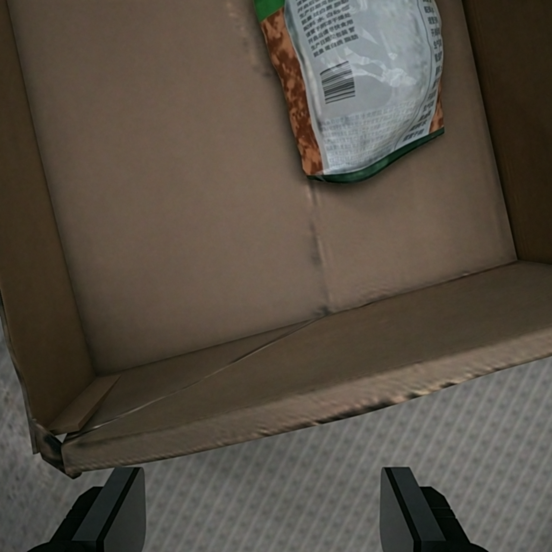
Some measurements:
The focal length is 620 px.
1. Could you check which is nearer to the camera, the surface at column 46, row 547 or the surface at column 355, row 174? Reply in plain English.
The surface at column 46, row 547, I think.
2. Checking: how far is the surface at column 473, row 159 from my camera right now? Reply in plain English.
Around 335 mm.
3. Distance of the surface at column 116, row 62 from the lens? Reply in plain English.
Around 327 mm.
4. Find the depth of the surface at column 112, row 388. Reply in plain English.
The surface at column 112, row 388 sits about 299 mm away.
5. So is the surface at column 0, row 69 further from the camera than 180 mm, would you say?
Yes.
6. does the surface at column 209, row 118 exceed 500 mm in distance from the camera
No.
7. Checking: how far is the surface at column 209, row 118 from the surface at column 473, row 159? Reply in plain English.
About 143 mm, straight-line.
